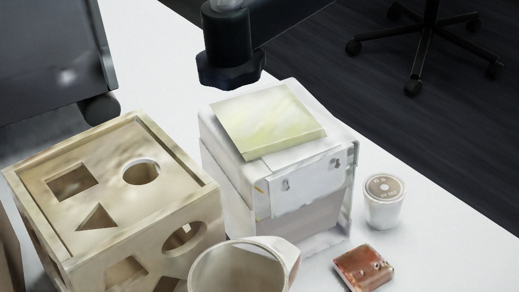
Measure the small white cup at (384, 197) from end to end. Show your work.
Actual size: about 6.4 cm
Endpoints: (384, 172), (384, 231)
Size in the image = 231 - 172 = 59 px
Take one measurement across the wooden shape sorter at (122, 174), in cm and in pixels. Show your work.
Actual size: about 11.9 cm
Endpoints: (45, 216), (166, 151)
Size in the image = sqrt((166 - 45)^2 + (216 - 151)^2) = 137 px
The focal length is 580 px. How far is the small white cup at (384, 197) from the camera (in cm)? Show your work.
Depth = focal length * actual size / size in the image = 580 * 6.4 / 59 = 62.9 cm
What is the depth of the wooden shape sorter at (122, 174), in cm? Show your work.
Depth = focal length * actual size / size in the image = 580 * 11.9 / 137 = 50.4 cm
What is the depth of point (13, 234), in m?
0.62
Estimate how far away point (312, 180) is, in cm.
53.0
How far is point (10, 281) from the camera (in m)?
0.53
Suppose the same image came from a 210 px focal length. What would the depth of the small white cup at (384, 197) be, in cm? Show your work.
Depth = focal length * actual size / size in the image = 210 * 6.4 / 59 = 22.8 cm
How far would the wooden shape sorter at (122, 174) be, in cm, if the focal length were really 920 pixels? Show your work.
Depth = focal length * actual size / size in the image = 920 * 11.9 / 137 = 79.9 cm
